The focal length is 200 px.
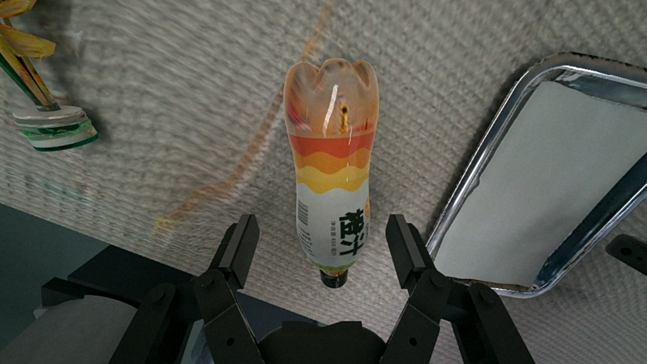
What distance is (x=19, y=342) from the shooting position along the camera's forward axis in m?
0.245

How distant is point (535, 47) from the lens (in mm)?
163

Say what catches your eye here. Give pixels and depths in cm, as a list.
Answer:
- white rectangular sheet [558, 141]: 19.1 cm
- orange drink bottle [321, 148]: 13.1 cm

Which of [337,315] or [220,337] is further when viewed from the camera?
[337,315]

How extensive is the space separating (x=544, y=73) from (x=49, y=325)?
0.591 m

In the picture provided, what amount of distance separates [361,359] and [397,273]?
0.179 ft

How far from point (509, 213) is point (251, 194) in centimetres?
28.7

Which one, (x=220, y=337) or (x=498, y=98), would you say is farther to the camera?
(x=498, y=98)

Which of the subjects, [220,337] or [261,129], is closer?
[220,337]

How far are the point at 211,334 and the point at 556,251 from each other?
1.218 ft

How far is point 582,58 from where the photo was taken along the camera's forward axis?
0.499 ft

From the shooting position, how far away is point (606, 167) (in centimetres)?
20.2

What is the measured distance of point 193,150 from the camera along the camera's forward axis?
0.201m

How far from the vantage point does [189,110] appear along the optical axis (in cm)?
18.5

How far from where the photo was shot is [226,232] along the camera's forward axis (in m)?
0.118

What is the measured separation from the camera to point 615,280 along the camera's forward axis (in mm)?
275

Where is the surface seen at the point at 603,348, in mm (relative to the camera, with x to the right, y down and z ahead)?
(476, 283, 345)

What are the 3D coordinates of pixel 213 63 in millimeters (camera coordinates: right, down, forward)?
(-91, -99, 169)
